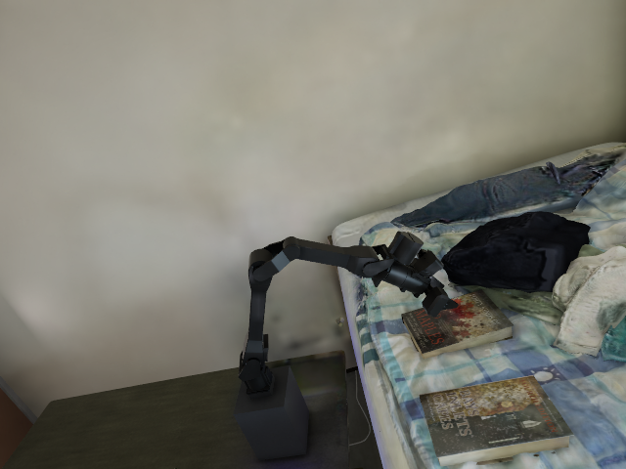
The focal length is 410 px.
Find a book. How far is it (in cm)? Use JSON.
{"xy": [451, 335], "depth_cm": 105.1}
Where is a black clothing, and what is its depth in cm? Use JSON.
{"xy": [514, 264], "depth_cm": 111.1}
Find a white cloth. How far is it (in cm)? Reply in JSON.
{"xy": [581, 288], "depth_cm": 101.2}
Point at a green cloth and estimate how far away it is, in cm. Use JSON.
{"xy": [525, 307], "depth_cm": 107.4}
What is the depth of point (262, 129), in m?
1.73
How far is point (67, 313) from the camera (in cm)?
202.6
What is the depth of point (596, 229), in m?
1.29
